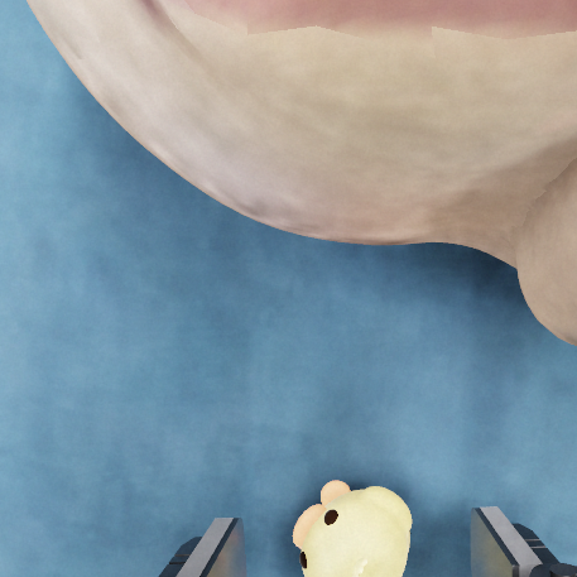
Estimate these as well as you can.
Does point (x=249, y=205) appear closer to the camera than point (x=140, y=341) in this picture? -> Yes
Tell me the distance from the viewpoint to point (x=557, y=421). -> 145 mm
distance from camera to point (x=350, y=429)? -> 152 mm
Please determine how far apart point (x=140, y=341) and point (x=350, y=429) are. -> 65 mm
